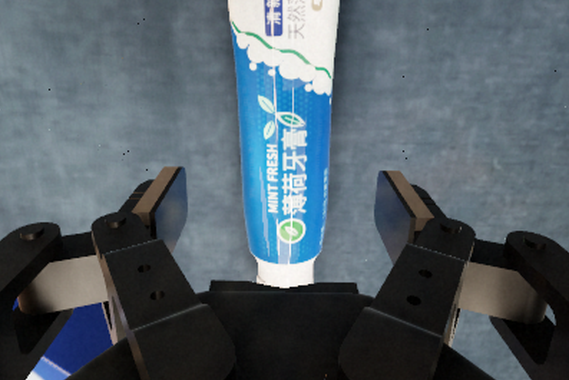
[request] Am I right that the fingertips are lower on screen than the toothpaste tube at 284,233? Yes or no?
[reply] No.
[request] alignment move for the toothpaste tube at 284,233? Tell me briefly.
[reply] That's 0.1 in to the right and 1.2 in down.
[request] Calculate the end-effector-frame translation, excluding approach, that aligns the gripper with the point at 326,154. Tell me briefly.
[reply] I'd say 0.8 in to the right and 0.0 in up.
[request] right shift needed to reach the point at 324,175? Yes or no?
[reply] Yes.
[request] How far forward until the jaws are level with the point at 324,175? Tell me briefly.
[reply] Around 1.4 in forward.
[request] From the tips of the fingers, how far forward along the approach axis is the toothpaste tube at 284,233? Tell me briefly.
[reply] About 0.9 in, forward only.
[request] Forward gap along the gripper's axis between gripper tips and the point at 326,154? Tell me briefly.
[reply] About 1.5 in.
